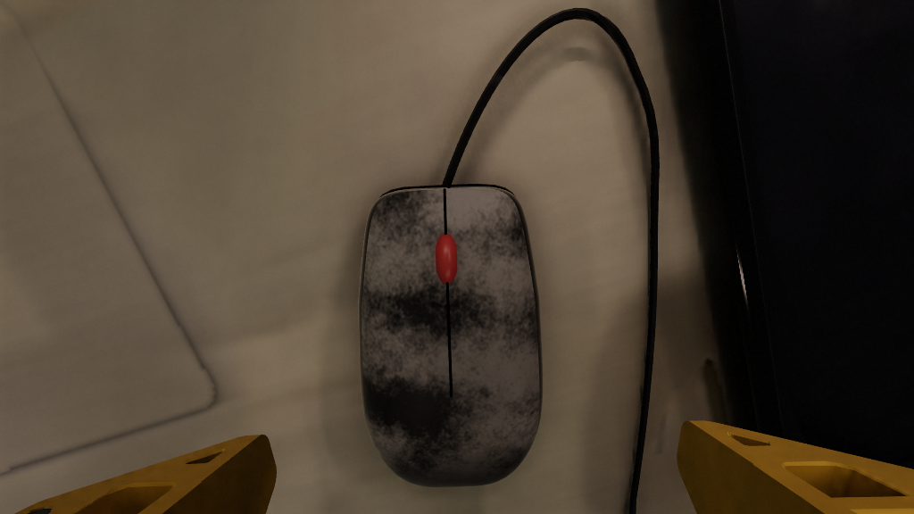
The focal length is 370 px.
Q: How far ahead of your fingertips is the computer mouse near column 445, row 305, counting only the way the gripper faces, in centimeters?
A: 2.4 cm
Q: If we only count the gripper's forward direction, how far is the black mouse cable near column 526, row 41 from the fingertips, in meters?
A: 0.054 m
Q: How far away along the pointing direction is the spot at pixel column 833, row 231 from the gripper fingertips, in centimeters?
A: 5.7 cm
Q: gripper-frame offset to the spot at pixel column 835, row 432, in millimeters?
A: right: 146 mm, down: 43 mm, forward: 48 mm
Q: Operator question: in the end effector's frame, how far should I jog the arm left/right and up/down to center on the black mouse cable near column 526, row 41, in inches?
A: right: 0.6 in, up: 3.7 in
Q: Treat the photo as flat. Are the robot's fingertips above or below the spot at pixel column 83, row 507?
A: above
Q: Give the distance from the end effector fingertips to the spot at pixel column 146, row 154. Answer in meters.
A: 0.138 m
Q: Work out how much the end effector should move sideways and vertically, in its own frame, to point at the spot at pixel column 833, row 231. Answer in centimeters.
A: right: 12.7 cm, up: 3.6 cm
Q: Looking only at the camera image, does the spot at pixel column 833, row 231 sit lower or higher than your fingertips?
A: higher
